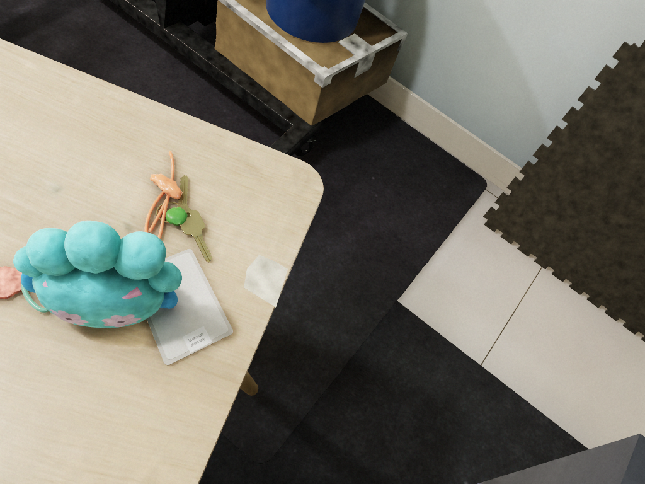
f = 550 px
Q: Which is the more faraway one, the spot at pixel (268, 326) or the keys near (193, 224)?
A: The spot at pixel (268, 326)
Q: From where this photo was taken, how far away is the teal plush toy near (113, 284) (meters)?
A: 0.37 metres
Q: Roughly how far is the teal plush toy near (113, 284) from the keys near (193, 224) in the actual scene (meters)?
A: 0.12 metres
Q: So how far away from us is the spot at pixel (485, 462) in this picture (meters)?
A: 1.20 metres
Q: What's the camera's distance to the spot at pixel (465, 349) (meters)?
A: 1.34 metres
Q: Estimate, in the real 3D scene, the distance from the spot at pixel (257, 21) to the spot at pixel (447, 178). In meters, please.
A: 0.69 metres
